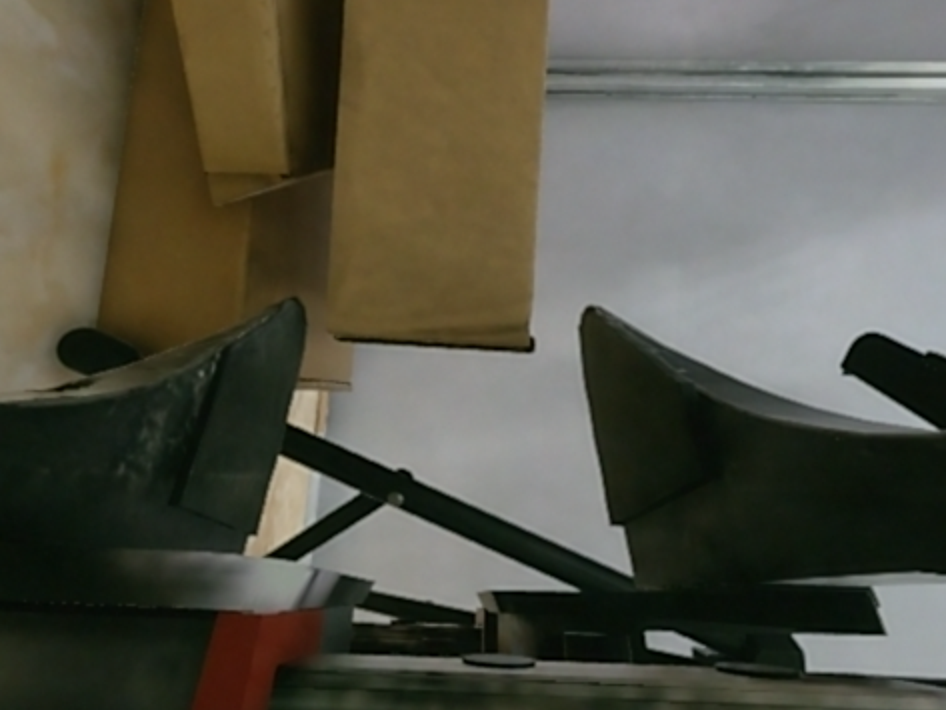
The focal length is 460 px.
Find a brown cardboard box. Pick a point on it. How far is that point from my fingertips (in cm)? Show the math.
Where the fingertips would meet: pixel (443, 296), depth ≈ 14.3 cm
Brown cardboard box: pixel (449, 121), depth ≈ 13.8 cm
Ahead = object depth − fingertip depth = 13.8 − 14.3 = -0.5 cm
Right of the fingertips ≈ 0.2 cm
Down from the fingertips ≈ -5.2 cm
Distance = √(ahead² + right² + down²) = √((-0.5)² + 0.2² + (-5.2)²) = 5.2 cm
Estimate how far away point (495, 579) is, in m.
0.46
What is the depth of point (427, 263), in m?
0.14
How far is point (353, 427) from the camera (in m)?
0.50
